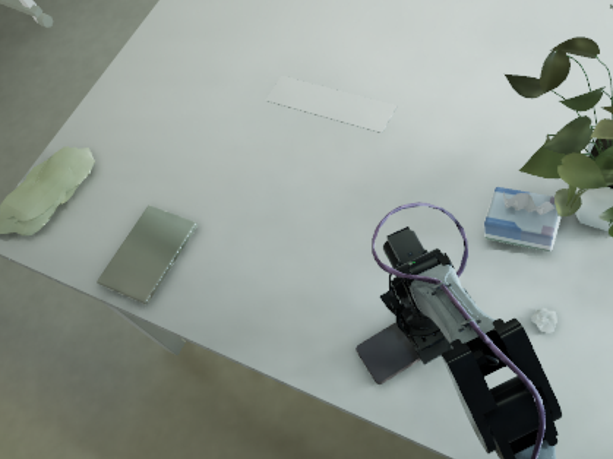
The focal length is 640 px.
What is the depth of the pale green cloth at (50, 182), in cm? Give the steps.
Physical size ≈ 25.8 cm
Opposite edges: (3, 233), (84, 147)
Apparent size = √((84 - 3)² + (233 - 147)²) = 118 px
Depth = focal length · physical size / apparent size = 640 · 25.8 / 118 = 139.9 cm
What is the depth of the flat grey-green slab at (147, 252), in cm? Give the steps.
Physical size ≈ 19.7 cm
Opposite edges: (121, 294), (173, 213)
Apparent size = √((173 - 121)² + (294 - 213)²) = 96 px
Depth = focal length · physical size / apparent size = 640 · 19.7 / 96 = 131.3 cm
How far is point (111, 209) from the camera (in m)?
1.38
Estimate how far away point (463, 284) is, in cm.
116.4
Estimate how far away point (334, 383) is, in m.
1.13
